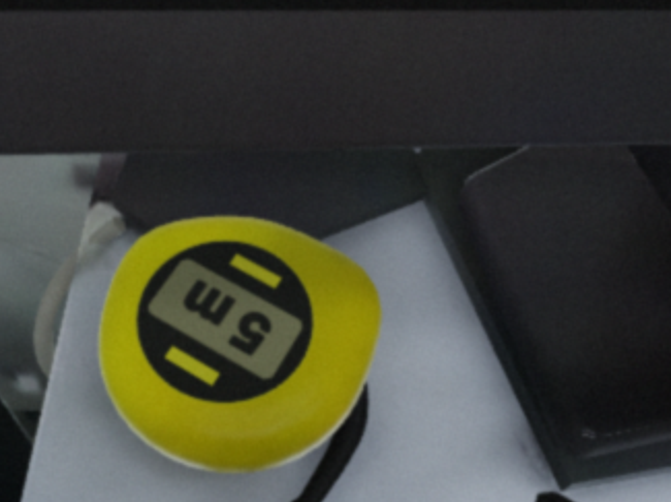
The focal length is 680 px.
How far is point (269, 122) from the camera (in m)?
0.08
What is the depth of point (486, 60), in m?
0.08
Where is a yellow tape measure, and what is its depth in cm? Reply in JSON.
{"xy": [184, 377], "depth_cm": 14.8}
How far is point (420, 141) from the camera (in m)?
0.09
